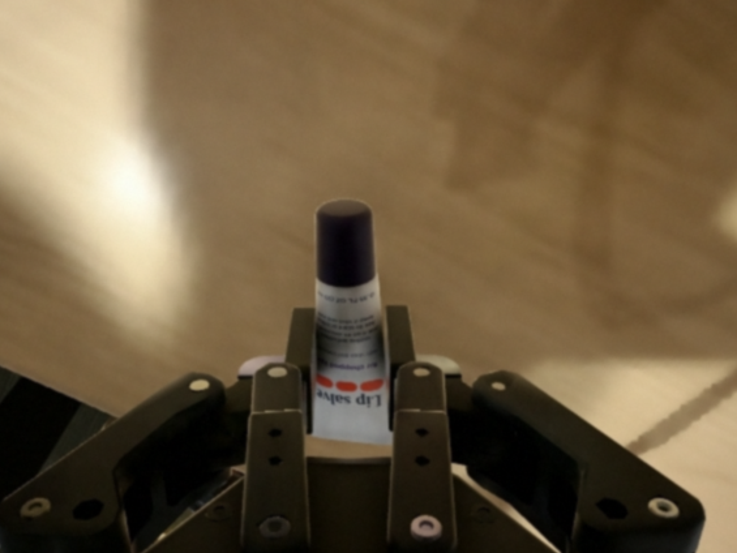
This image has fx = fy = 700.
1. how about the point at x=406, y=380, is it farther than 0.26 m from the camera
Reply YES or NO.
NO
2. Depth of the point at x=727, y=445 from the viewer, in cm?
Somewhere near 31.6 cm.
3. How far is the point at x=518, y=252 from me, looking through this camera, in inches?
10.9 in.
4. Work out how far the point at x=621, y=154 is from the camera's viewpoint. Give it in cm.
The depth is 26.2 cm.
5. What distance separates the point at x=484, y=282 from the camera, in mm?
282 mm.
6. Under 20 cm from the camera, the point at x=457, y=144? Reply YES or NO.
NO
